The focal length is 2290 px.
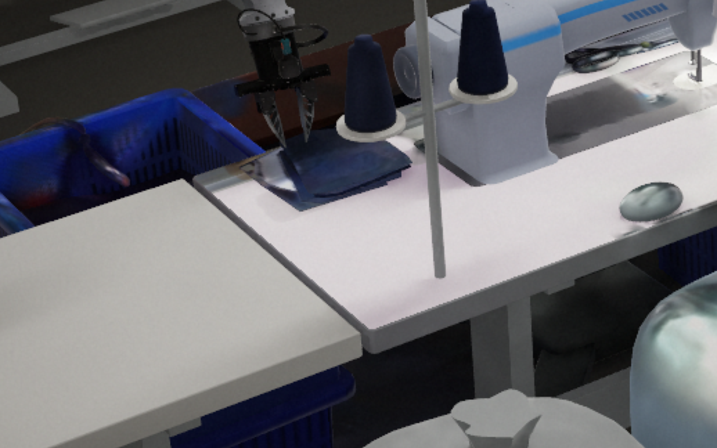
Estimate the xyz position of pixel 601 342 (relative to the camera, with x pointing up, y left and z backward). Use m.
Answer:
(-0.208, -0.427, -4.028)

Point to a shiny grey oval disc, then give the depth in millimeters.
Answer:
(656, 208), 3177 millimeters

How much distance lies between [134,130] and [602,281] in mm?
890

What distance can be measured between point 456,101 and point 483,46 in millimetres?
86

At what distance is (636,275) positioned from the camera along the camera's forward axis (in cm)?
415.3

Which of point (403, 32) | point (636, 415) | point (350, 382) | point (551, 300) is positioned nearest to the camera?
point (636, 415)

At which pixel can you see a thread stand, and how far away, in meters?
(353, 136), 2.908 meters

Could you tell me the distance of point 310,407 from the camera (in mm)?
3632

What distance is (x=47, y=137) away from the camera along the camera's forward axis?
3876mm

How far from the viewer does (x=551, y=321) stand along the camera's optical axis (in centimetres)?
404.1

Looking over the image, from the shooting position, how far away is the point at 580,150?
11.097 ft

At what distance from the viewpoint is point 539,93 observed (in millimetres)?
3300

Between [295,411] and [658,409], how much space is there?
76.2cm

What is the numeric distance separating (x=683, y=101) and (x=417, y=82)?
1.594 ft

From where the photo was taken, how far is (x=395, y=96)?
14.110 ft

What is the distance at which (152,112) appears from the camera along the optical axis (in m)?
3.961

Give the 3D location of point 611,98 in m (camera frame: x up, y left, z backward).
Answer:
(0.192, -0.388, -3.520)

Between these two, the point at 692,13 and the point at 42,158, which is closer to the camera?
the point at 692,13
